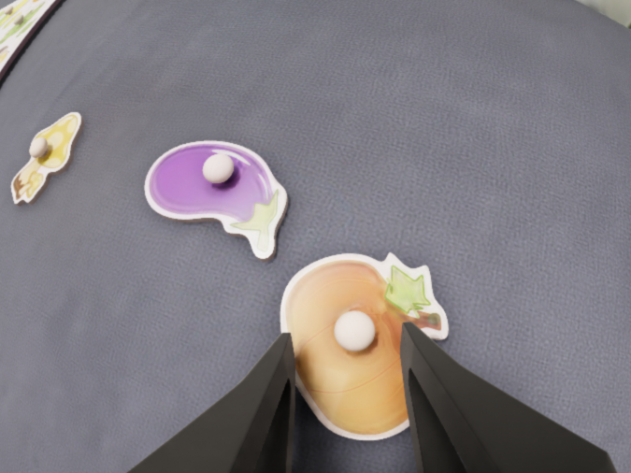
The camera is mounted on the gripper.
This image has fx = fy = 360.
1. Is pixel column 615, row 74 leftwards compared to the claw? Reply YES or NO.
NO
2. Distance and direction, both horizontal and vertical, from the gripper's aim to pixel column 150, row 74 (meters)? Leave out the unit. Use signs: + is right and down.
[-0.114, -0.086]
3. How should the TCP move vertically in its camera image, up or down, to point straight at pixel column 615, row 74?
up
